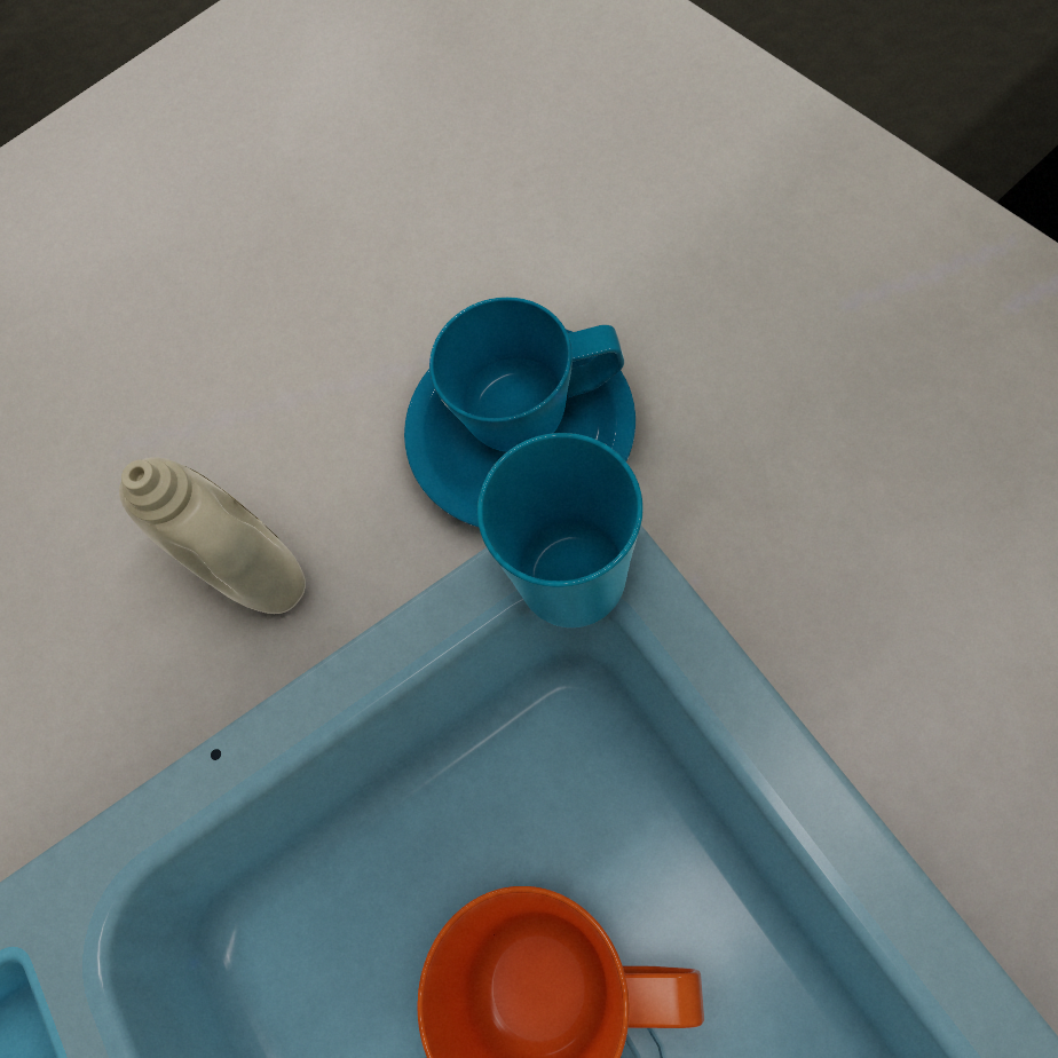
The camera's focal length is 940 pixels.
Measured across, the cream bottle comes to 3.0cm.
distance from the orange cup near (505, 973) to the cream bottle near (270, 570) is roughly 16.0cm
The distance from the camera to the orange cup near (505, 973) comes out to 28.5cm.
